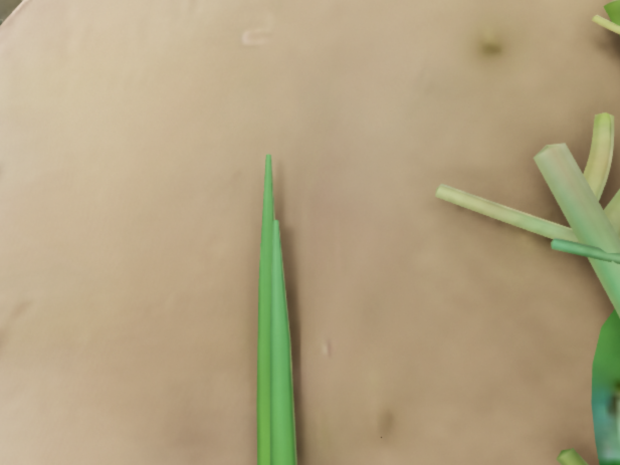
[request] Please compute the straight-line distance between the point at (577, 171) and the chive stalk at (275, 418). Answer in centimetres.
[reply] Best guess: 8.2cm.
[request] Using depth, how far is the point at (285, 344) from the point at (618, 405)? Answer in centimetres.
[reply] ~7.3cm
[request] how far away is the point at (577, 171) from the camera in this shot
Answer in centimetres.
[reply] Approximately 8.6cm.
[request] what's the real distance the point at (619, 355) to the point at (614, 5)
Answer in centimetres.
[reply] Straight line: 7.7cm.
[request] Tell me the distance between the camera and the chive stalk at (275, 418). Answer in centimetres.
[reply] Its depth is about 9.6cm.
